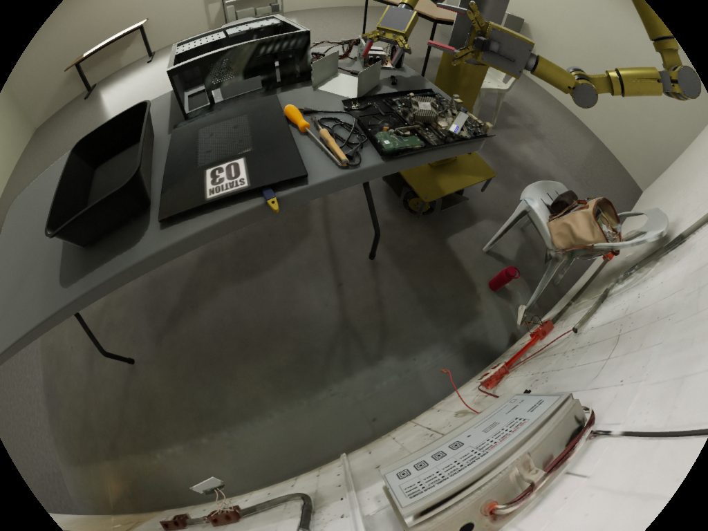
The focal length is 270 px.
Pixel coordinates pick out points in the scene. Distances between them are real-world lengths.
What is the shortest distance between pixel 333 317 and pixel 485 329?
0.70 metres

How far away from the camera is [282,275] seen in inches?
47.19

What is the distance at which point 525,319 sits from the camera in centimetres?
92.4

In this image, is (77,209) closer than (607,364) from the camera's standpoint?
No

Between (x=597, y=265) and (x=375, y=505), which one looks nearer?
(x=375, y=505)

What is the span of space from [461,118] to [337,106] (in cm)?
33.2

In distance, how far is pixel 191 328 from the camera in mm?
1056

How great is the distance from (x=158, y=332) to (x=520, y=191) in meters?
2.29

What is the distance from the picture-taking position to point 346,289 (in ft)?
3.90

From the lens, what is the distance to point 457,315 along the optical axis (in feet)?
3.82

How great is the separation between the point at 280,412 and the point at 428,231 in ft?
3.58

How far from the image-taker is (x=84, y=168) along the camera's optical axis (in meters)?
0.46

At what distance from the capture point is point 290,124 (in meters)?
0.59

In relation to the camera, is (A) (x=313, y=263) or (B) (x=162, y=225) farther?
(A) (x=313, y=263)

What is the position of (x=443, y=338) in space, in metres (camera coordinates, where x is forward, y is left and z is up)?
(1.116, -0.392, -0.319)

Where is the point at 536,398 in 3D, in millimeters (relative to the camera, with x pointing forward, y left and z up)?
(335, -298, -217)

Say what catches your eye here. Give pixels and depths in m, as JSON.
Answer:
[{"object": "plastic chair", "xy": [655, 228], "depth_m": 0.548}, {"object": "black computer side panel", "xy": [220, 142], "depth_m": 0.536}, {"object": "beige handbag", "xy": [589, 219], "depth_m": 0.743}, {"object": "black computer case", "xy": [205, 90], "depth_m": 0.676}, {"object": "black plastic tub", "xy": [112, 151], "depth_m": 0.522}]

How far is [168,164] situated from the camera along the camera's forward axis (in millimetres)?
504
